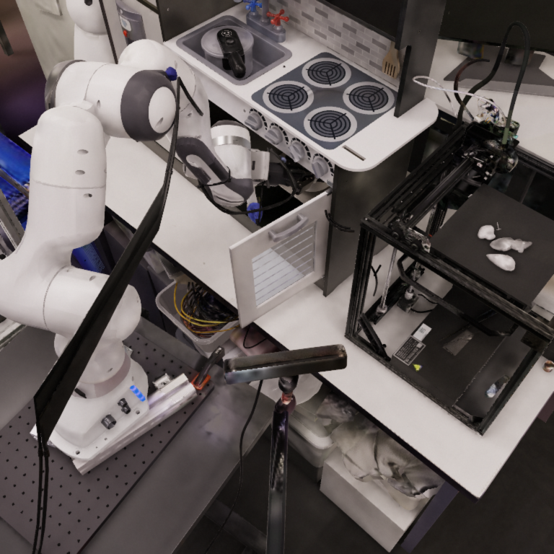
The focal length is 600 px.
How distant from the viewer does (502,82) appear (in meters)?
1.474

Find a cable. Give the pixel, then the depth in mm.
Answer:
[205, 310], 2039 mm

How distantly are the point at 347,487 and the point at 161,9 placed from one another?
1.522 m

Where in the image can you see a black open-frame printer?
[499, 376]

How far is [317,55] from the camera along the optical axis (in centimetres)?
148.2

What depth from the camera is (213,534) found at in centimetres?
215.9

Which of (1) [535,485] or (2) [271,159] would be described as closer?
(2) [271,159]

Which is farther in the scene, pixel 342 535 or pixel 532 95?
pixel 342 535

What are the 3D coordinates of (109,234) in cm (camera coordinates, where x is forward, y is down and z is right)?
(227.3, -16.2, -63.3)

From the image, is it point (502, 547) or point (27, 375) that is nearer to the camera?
point (27, 375)

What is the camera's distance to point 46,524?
113.3 centimetres

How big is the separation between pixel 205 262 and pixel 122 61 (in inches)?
33.55

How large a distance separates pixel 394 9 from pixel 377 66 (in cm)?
20.0

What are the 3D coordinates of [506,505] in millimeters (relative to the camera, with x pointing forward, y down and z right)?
(2203, 835, 840)

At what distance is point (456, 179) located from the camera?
1.245 m

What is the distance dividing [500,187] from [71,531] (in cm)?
156.0

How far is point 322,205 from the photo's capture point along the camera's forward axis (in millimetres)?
1384

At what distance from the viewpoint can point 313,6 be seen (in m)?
1.455

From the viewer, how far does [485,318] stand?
1.542 m
